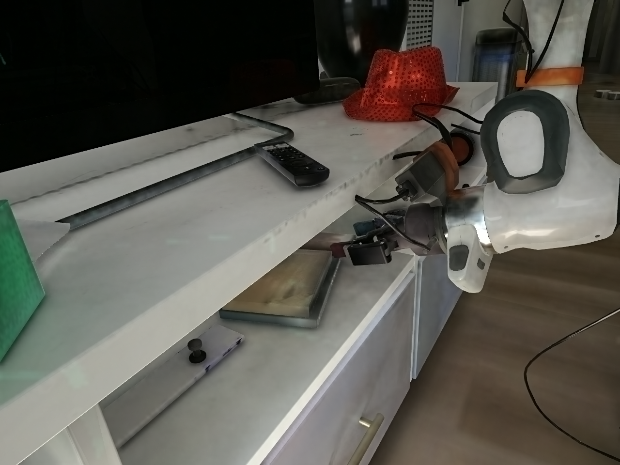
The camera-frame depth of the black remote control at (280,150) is 0.481 meters.
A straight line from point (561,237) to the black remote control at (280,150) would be 0.320 meters long.
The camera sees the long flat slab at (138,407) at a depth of 0.423 meters.
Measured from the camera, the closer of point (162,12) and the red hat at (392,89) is point (162,12).
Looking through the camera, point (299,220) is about 0.363 meters away.
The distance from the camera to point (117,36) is 0.463 meters.
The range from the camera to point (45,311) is 0.249 meters.
